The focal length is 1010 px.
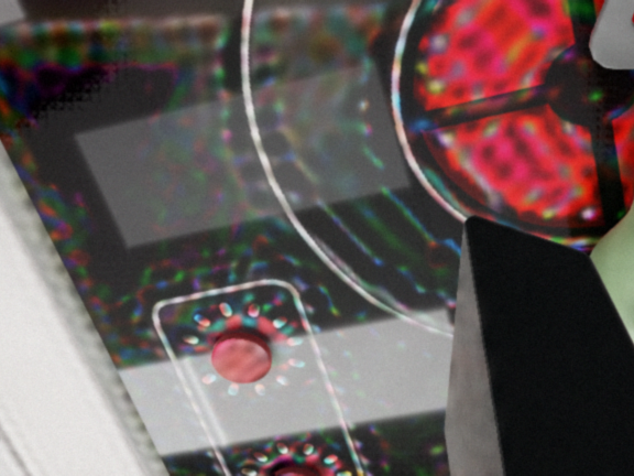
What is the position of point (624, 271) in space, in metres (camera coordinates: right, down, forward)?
(0.048, 0.005, 0.156)

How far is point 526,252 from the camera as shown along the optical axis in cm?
7.7

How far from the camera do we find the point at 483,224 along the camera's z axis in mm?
80

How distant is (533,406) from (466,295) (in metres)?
0.016

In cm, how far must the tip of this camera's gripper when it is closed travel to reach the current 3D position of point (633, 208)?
9.1

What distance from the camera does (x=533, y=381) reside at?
0.219 ft

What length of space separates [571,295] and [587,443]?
0.045 ft

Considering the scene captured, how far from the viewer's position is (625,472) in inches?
2.40

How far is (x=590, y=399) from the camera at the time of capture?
66mm

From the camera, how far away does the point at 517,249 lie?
78mm

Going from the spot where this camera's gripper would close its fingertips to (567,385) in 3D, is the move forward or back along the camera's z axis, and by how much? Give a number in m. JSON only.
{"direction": "back", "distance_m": 0.023}

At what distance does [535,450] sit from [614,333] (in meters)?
0.013

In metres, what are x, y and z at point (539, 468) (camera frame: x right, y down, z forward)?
(0.013, 0.014, 0.061)

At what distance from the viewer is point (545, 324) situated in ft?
0.233

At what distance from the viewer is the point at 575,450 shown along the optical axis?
6.2cm

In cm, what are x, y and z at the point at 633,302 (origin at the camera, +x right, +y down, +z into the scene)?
(4.9, 1.0, 15.6)

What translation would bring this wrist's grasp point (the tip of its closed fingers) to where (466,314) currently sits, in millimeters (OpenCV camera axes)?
(21, -4, -9)

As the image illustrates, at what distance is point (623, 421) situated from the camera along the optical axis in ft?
0.210
